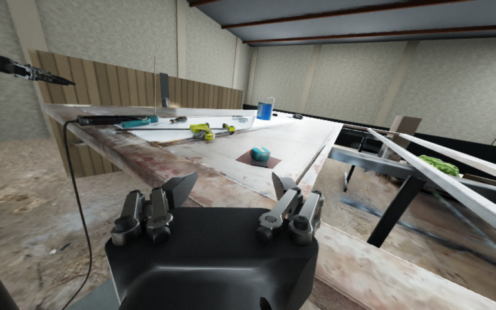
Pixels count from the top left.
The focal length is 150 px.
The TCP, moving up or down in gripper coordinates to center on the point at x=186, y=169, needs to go 0.059 m down.
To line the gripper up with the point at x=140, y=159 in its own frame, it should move 0.260 m to the left and 0.040 m down.
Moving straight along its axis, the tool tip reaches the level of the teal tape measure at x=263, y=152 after 0.278 m.
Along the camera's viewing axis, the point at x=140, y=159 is 0.386 m out.
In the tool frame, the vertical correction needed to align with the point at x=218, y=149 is 0.045 m down.
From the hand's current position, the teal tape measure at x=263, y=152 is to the right.
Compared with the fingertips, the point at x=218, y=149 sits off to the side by 0.089 m to the left.
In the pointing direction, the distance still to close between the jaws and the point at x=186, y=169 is 0.179 m.
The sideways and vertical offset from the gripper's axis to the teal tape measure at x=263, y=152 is 0.064 m to the right and 0.037 m down.
